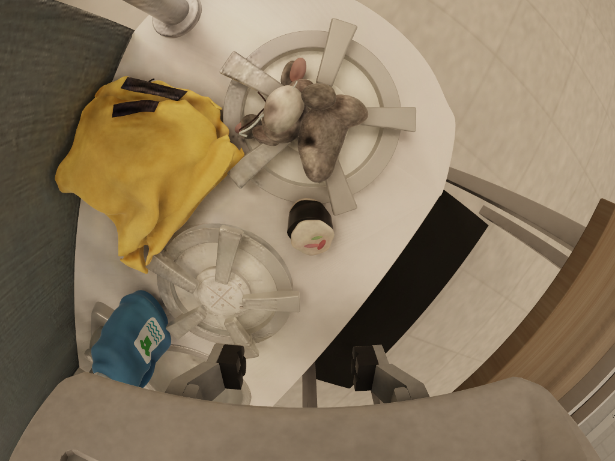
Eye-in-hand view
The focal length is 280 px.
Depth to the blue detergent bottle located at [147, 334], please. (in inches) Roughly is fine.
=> 8
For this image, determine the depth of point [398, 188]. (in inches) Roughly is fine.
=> 8
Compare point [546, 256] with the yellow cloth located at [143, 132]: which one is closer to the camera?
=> yellow cloth located at [143, 132]
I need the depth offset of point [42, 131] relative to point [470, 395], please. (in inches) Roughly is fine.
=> 2
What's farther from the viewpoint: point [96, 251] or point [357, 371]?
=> point [96, 251]
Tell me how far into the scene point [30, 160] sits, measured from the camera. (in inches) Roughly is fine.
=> 5
